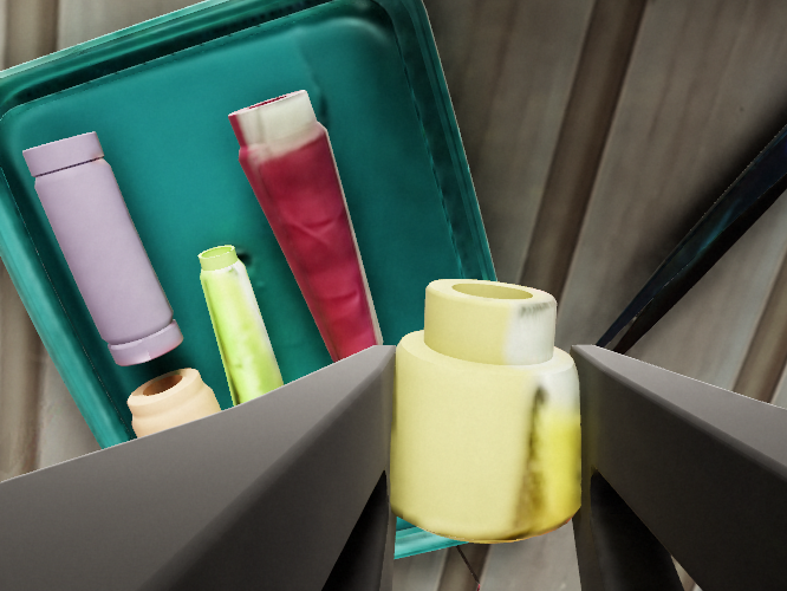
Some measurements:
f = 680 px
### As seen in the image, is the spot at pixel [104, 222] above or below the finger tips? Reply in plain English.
The spot at pixel [104, 222] appears above the finger tips in the image.

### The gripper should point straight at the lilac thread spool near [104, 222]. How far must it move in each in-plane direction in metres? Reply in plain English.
0.067 metres left and 0.004 metres up, roughly.

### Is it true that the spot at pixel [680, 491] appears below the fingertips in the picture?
Yes.

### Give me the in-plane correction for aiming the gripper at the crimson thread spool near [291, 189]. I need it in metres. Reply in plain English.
Shift it 0.032 metres left and 0.011 metres up.

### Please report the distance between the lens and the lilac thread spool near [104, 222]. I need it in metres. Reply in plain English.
It's about 0.126 metres away.

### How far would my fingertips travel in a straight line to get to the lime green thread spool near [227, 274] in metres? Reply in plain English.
Approximately 0.073 metres.

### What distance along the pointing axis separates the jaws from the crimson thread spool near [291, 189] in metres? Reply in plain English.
Something like 0.049 metres.

